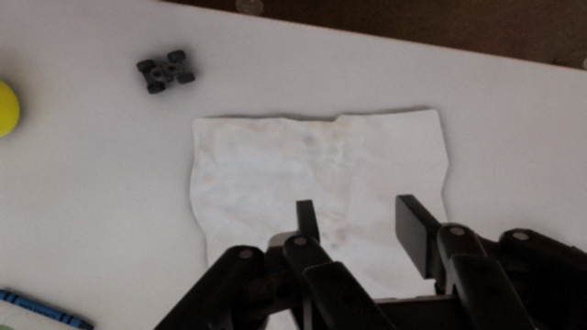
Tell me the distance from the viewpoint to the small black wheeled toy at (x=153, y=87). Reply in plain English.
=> The camera is 10.9 inches from the small black wheeled toy at (x=153, y=87).
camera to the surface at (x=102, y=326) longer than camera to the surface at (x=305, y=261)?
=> Yes
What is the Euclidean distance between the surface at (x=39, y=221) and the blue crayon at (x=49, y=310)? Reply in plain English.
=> 3.2 inches
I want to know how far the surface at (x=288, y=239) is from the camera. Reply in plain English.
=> Approximately 4.9 inches.
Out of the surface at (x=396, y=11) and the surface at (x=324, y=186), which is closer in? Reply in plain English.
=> The closer one is the surface at (x=324, y=186).
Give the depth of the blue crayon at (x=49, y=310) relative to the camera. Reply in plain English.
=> The depth is 12.8 inches.
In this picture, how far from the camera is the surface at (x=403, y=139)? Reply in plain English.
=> 11.5 inches.
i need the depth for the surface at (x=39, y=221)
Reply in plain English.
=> Depth: 12.4 inches.
